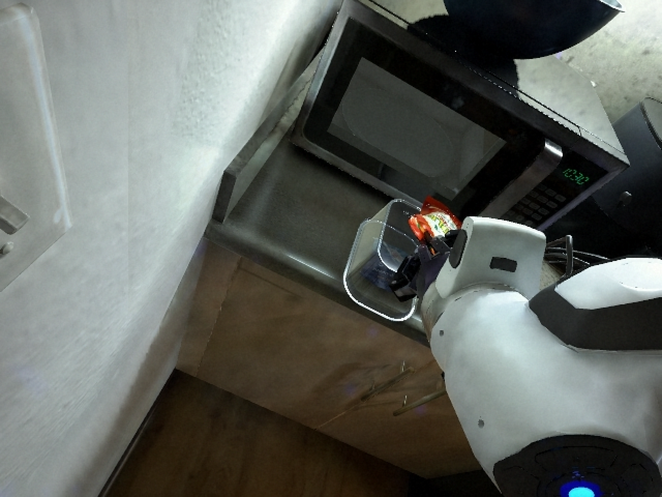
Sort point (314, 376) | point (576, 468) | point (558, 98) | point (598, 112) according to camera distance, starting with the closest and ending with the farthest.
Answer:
point (576, 468)
point (558, 98)
point (598, 112)
point (314, 376)

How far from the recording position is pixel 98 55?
0.160m

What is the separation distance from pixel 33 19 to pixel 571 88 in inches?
30.86

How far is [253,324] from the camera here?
794 millimetres

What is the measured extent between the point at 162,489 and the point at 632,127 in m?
1.411

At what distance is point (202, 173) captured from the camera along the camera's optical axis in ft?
1.295

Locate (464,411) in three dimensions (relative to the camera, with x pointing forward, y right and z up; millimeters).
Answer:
(226, 80, -97)

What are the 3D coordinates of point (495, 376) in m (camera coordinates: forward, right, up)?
(0.214, 0.094, -0.072)

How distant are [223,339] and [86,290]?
652mm

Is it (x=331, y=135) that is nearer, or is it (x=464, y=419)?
(x=464, y=419)

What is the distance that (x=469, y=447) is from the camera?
0.948 m

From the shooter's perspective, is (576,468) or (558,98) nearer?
(576,468)

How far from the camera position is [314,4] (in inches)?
19.98

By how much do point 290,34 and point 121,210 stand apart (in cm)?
32.4

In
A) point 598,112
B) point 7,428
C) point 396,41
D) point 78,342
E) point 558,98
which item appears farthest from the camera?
point 598,112

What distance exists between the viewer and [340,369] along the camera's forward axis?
83.2 centimetres

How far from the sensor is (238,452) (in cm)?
116.6

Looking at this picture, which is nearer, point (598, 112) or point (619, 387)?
point (619, 387)

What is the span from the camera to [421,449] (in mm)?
1048

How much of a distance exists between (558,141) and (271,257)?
453 mm

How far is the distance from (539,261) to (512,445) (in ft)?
0.521

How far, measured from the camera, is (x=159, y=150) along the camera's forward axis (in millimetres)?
266

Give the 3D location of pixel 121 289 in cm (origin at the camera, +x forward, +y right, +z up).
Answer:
(33.4, -18.5, -3.6)
